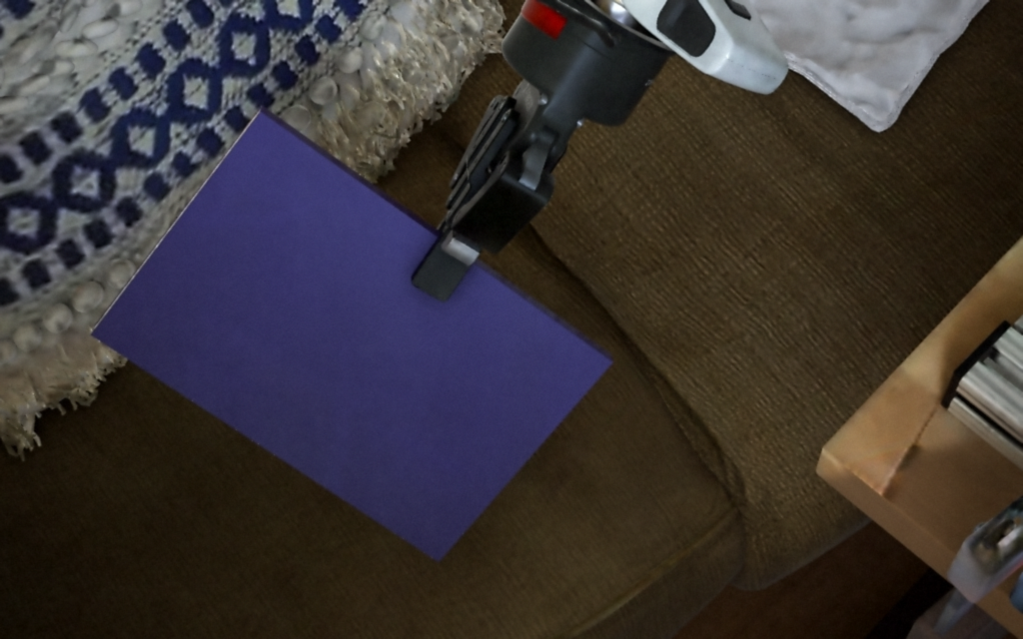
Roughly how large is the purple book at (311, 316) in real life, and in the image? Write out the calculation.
Real span ~ 23.0 cm
Endpoints: (174, 219), (522, 465)
Apparent span = sqrt((522 - 174)**2 + (465 - 219)**2) = 426 px
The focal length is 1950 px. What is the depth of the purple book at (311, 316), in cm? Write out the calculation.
Distance = focal length * real span / apparent span = 1950 * 23.0 / 426 = 105.3 cm
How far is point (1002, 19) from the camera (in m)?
1.309
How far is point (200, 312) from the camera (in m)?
1.018
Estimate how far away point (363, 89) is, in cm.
123.7
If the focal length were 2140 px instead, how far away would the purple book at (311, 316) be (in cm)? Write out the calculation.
Distance = focal length * real span / apparent span = 2140 * 23.0 / 426 = 115.5 cm
